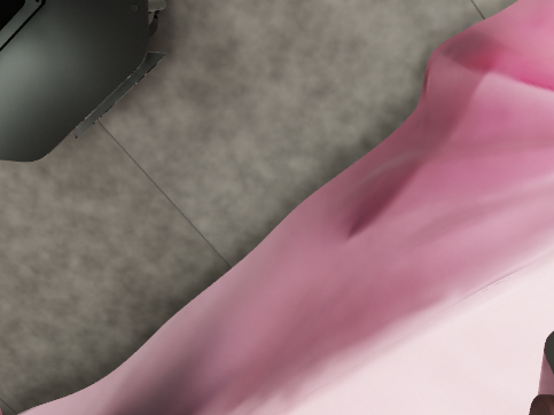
point (x=172, y=34) depth value: 45 in
point (x=528, y=330)/point (x=157, y=95) farther from lens: Point (x=157, y=95)
point (x=428, y=329) z distance from camera: 18 in
point (x=157, y=95) ↔ point (x=172, y=34) distance: 6 in
camera range to point (x=196, y=16): 44 in
point (x=43, y=333) camera range: 60 in
